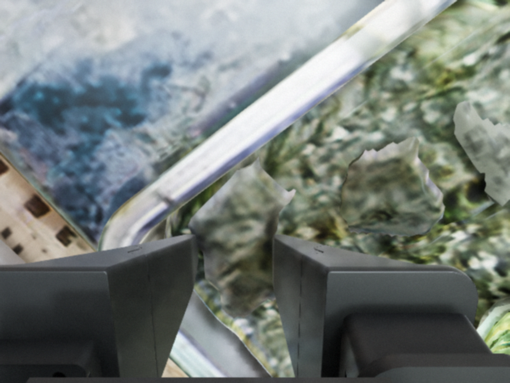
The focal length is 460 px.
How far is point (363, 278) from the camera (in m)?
0.085
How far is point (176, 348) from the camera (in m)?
0.199
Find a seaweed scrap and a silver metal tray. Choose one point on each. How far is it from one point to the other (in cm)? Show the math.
Seaweed scrap: pixel (224, 225), depth: about 15.3 cm
Silver metal tray: pixel (378, 35), depth: about 15.6 cm
Gap in the image plane: about 8.3 cm
Depth gap = 15.6 - 15.3 = 0.3 cm
Distance = sqrt(gap in the image plane^2 + depth gap^2) = sqrt(8.3^2 + 0.3^2) = 8.3 cm
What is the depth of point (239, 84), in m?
0.198
